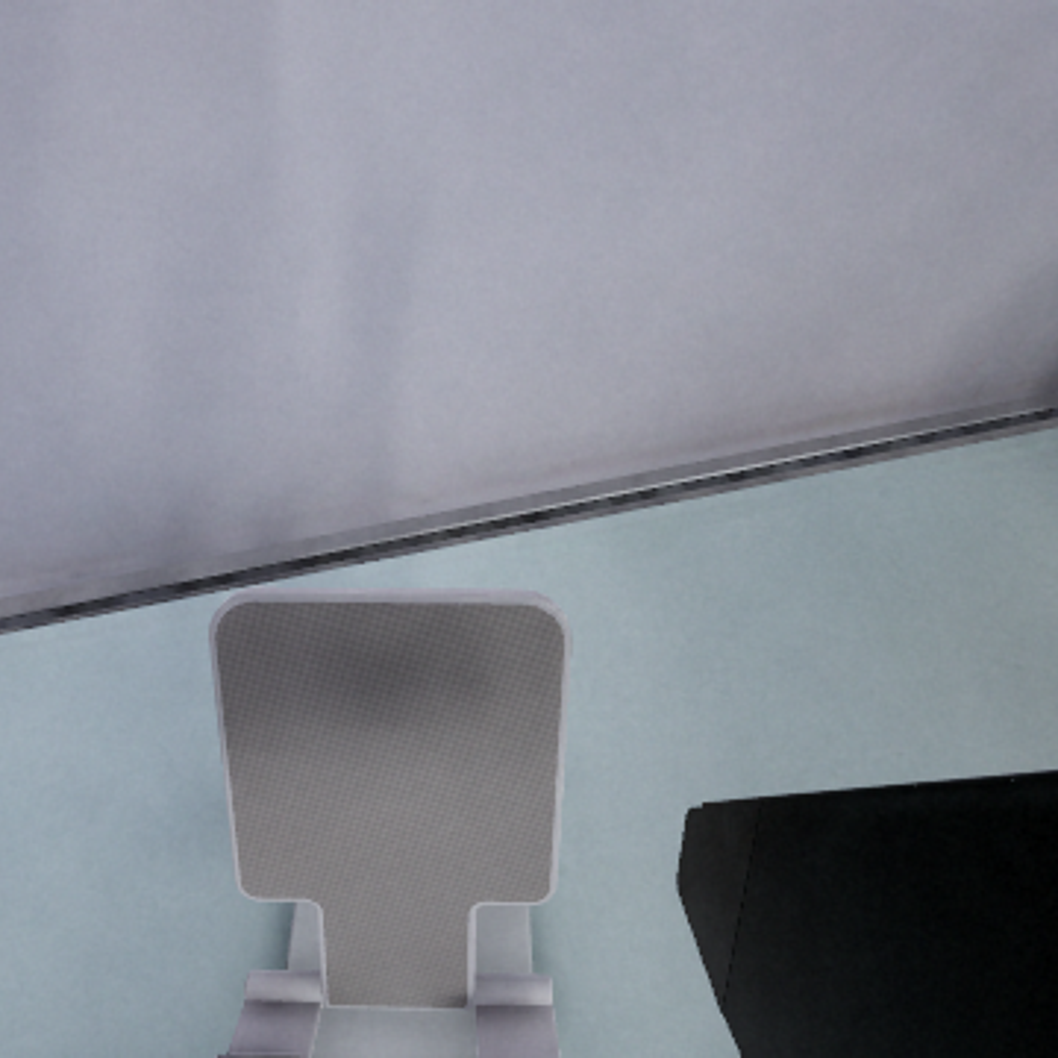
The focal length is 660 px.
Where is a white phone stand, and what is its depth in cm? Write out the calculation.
Position in the image: (383, 700)
Opposite edges: (229, 821), (561, 821)
Size in the image = 561 - 229 = 332 px
Real size ≈ 6.3 cm
Depth = focal length * real size / size in the image = 660 * 6.3 / 332 = 12.5 cm
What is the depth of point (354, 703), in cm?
11.8
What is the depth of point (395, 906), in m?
0.131
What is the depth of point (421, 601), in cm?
11.2
